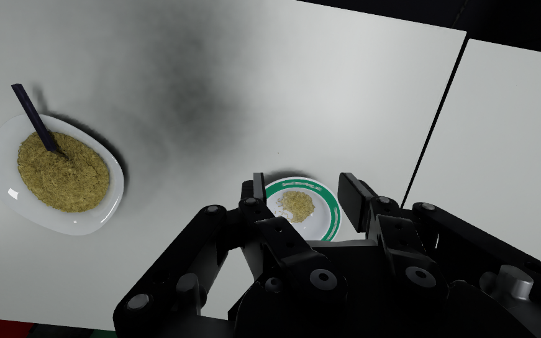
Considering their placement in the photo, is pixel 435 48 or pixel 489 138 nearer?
pixel 435 48

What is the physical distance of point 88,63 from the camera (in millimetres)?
364

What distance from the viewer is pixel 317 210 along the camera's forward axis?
1.524 feet

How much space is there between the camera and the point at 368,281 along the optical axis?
7.5 cm

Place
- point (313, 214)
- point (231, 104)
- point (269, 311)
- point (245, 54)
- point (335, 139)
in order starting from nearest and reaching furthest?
point (269, 311)
point (245, 54)
point (231, 104)
point (335, 139)
point (313, 214)

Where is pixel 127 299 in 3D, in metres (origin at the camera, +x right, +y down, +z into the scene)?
(-0.039, 0.035, 0.068)

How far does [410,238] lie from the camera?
87 millimetres

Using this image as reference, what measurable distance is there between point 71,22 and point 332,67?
41.1 cm

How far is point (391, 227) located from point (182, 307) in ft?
0.248

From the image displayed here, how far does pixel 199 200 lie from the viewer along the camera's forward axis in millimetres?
470

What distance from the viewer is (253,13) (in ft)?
1.125

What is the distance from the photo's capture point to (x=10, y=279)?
1.762ft

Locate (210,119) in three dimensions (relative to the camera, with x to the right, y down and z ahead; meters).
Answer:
(-0.103, -0.088, 0.407)

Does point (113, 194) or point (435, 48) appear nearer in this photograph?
point (435, 48)

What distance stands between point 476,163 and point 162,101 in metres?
0.574

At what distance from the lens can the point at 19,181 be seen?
42.1cm

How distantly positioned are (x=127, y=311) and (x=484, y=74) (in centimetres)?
54.0
